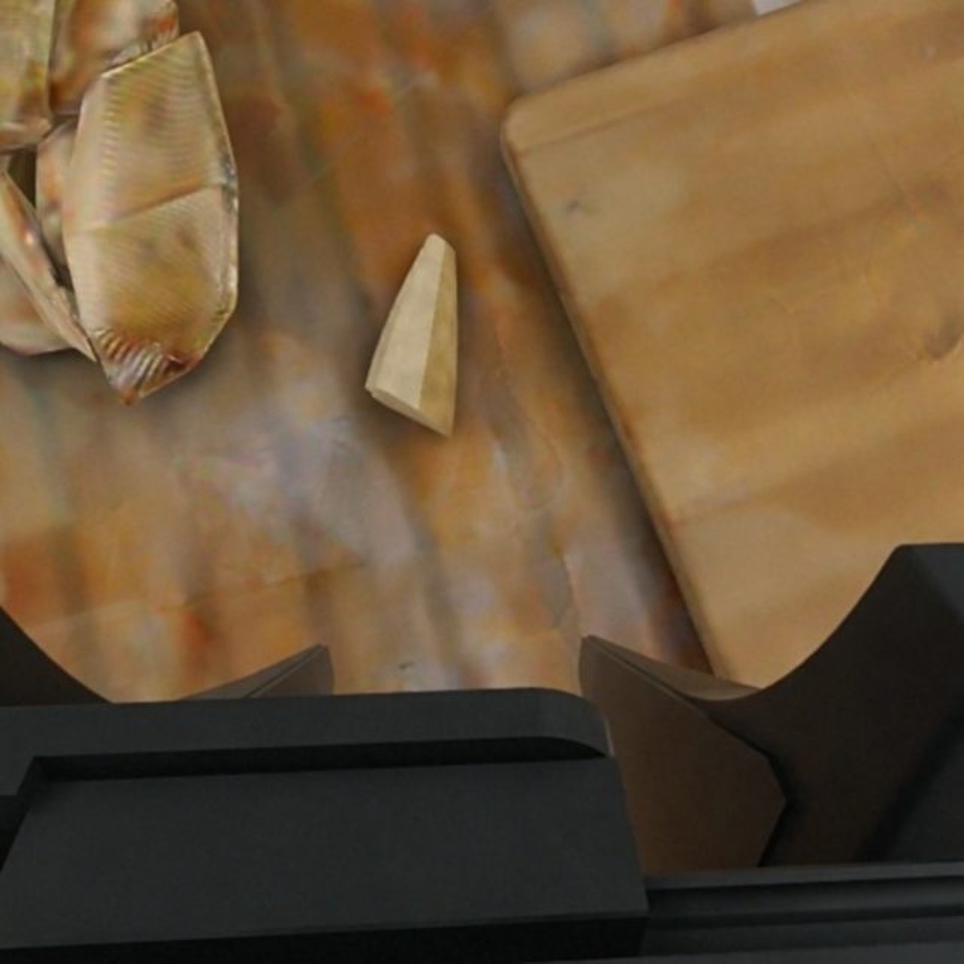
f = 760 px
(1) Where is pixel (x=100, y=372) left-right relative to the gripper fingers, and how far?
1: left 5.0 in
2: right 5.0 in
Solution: 1
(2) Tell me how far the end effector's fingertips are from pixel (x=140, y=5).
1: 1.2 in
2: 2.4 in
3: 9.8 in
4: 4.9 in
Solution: 3
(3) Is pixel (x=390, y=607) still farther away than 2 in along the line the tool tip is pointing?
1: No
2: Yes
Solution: 2
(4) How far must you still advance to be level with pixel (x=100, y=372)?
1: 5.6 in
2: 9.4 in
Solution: 1
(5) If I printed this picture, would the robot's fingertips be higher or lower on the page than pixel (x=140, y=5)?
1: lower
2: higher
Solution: 1
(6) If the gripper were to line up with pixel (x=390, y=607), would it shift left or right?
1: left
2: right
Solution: 1
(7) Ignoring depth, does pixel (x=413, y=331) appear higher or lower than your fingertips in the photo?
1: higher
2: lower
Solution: 1
